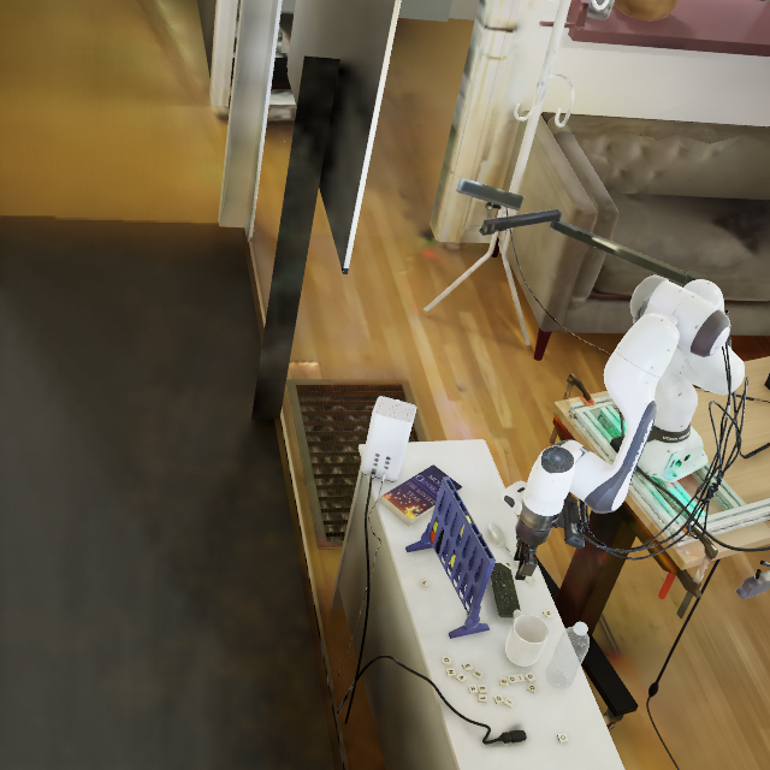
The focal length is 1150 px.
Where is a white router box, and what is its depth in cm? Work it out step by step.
Location: (384, 448)
Endpoints: (376, 477), (397, 400)
Apparent size = sqrt((397 - 376)^2 + (477 - 400)^2) = 80 px
Physical size ≈ 21.1 cm
Distance = focal length * physical size / apparent size = 1150 * 21.1 / 80 = 303.3 cm
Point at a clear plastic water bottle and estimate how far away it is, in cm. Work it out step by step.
Location: (561, 667)
Endpoints: (553, 652), (580, 665)
Apparent size = sqrt((580 - 553)^2 + (665 - 652)^2) = 30 px
Physical size ≈ 6.3 cm
Distance = focal length * physical size / apparent size = 1150 * 6.3 / 30 = 241.5 cm
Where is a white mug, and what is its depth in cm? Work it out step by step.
Location: (528, 641)
Endpoints: (520, 665), (533, 614)
Apparent size = sqrt((533 - 520)^2 + (665 - 614)^2) = 53 px
Physical size ≈ 11.4 cm
Distance = focal length * physical size / apparent size = 1150 * 11.4 / 53 = 247.4 cm
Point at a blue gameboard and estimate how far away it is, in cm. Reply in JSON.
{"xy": [467, 550], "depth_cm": 256.8}
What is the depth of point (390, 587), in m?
2.825
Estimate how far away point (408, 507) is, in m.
2.861
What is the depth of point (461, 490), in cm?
297.9
